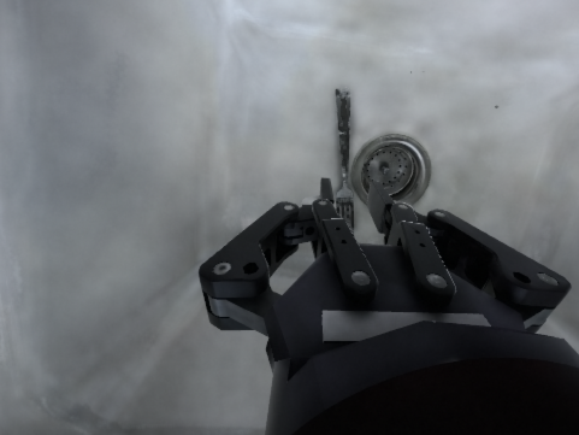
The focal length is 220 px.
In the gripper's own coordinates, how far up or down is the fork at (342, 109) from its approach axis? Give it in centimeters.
4.4 centimeters up

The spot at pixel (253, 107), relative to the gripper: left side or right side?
left

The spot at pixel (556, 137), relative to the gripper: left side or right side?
right

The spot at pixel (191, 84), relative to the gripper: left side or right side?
left

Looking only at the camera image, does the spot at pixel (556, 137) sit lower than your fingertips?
no

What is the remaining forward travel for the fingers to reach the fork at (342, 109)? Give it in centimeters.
15.8 centimeters

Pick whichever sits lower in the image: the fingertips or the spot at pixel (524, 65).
the fingertips

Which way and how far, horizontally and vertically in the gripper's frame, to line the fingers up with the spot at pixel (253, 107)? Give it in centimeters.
10.5 centimeters left; 4.6 centimeters up

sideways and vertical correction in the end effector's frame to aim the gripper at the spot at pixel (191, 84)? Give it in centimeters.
15.5 centimeters left; 7.3 centimeters up

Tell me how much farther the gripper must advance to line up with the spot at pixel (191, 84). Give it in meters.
0.112 meters

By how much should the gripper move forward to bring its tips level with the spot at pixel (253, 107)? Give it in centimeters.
16.1 centimeters

